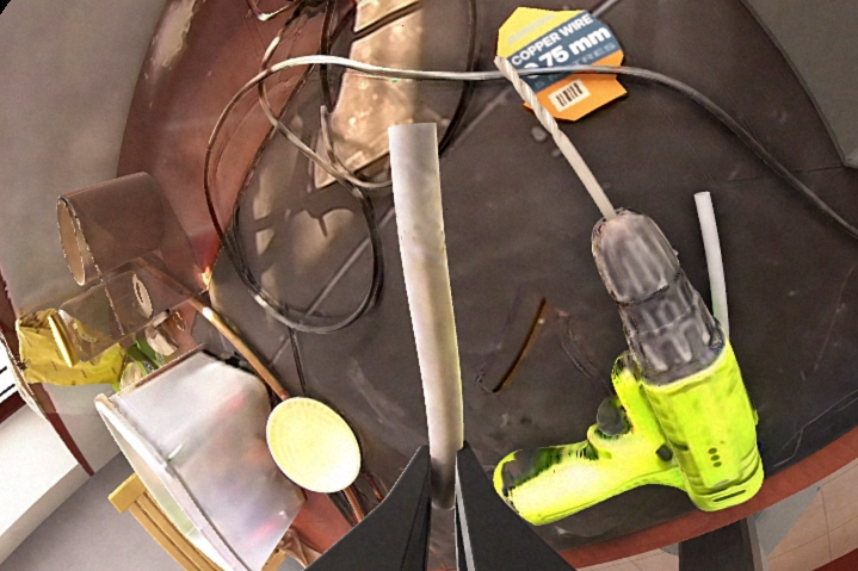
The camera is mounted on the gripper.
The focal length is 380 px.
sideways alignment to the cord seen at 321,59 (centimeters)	6.0 left
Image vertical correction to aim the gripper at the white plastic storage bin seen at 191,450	down
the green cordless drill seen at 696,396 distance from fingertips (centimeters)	11.0
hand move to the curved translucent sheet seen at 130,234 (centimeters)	27.9 left, 5.1 up, 16.7 forward
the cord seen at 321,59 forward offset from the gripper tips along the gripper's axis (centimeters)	10.1
